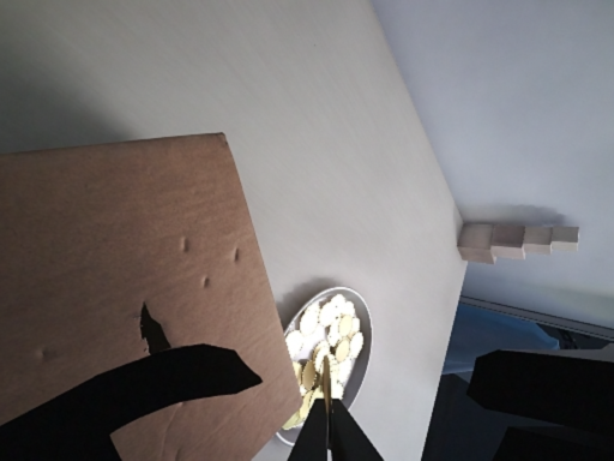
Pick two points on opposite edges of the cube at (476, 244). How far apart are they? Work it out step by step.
Physical span: about 10.8 cm
Endpoints: (476, 262), (477, 224)
Span in pixels = sqrt((477 - 476)^2 + (262 - 224)^2) = 38 px
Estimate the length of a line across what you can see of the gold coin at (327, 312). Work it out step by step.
Physical span: about 3.4 cm
Endpoints: (327, 302), (327, 326)
Span in pixels = 326 - 302 = 24 px
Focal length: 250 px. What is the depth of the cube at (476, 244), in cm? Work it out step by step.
Distance from the camera = focal length * physical span / span in pixels = 250 * 10.8 / 38 = 71.1 cm
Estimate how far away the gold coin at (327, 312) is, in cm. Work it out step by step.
Distance from the camera = focal length * physical span / span in pixels = 250 * 3.4 / 24 = 35.4 cm
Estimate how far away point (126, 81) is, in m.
0.189
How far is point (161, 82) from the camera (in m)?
0.204
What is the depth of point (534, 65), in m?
0.364
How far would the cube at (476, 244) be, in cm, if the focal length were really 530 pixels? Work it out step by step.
Distance from the camera = focal length * physical span / span in pixels = 530 * 10.8 / 38 = 150.6 cm
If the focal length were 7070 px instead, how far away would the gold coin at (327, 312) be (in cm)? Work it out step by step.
Distance from the camera = focal length * physical span / span in pixels = 7070 * 3.4 / 24 = 1001.6 cm
